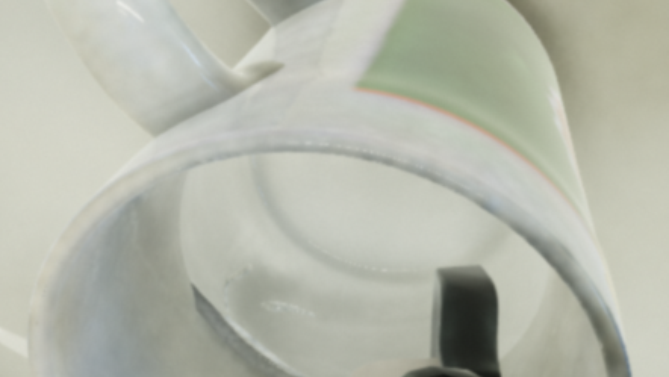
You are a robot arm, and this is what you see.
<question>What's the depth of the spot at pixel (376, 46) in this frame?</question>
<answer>17.9 cm.</answer>
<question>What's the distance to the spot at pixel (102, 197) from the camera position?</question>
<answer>15.3 cm.</answer>
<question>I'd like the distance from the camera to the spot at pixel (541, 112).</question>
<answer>18.9 cm.</answer>
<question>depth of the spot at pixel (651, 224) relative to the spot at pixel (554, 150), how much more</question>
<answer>7.6 cm.</answer>
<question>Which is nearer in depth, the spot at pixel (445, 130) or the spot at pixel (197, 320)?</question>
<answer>The spot at pixel (445, 130).</answer>
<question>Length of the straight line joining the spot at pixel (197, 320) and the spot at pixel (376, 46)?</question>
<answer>7.0 cm.</answer>
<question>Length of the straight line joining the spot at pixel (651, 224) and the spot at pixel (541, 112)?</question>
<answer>8.0 cm.</answer>
